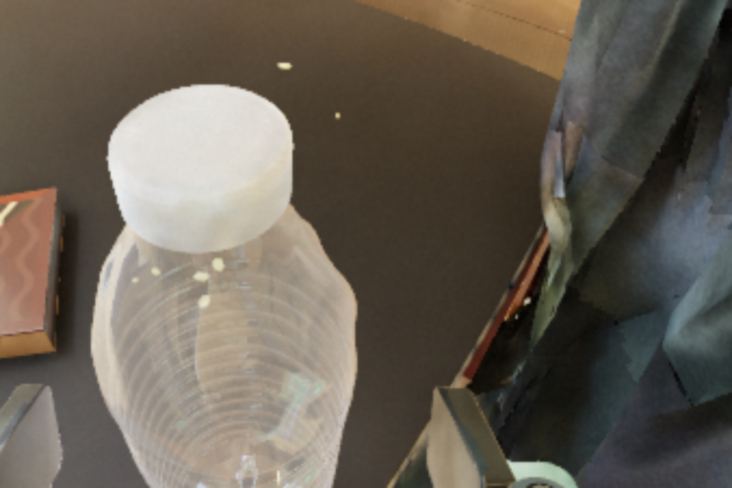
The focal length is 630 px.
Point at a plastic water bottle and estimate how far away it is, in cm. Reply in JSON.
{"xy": [245, 428], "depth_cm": 12.0}
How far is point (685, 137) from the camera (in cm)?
24.6
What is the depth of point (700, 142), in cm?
23.4
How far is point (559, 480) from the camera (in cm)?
10.3
